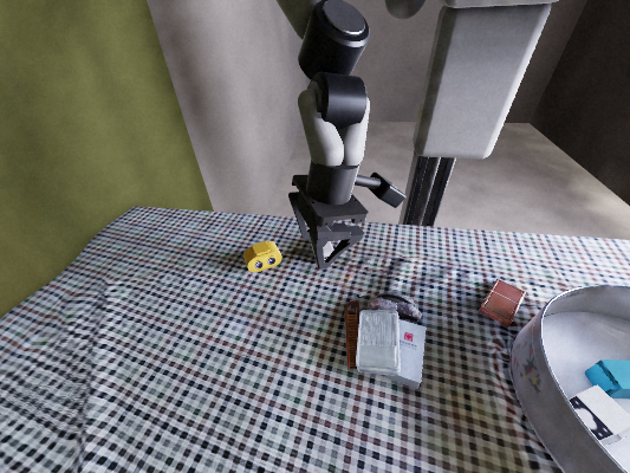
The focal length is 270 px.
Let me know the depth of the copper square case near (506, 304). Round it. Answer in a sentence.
It's roughly 42 centimetres from the lens.
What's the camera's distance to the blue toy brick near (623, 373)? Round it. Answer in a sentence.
It's 32 centimetres away.
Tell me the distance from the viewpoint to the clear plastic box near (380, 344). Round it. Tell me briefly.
Looks like 36 centimetres.
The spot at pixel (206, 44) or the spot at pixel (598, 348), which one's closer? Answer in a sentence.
The spot at pixel (598, 348) is closer.
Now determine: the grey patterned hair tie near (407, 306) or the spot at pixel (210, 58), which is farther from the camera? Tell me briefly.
The spot at pixel (210, 58), I'd say.
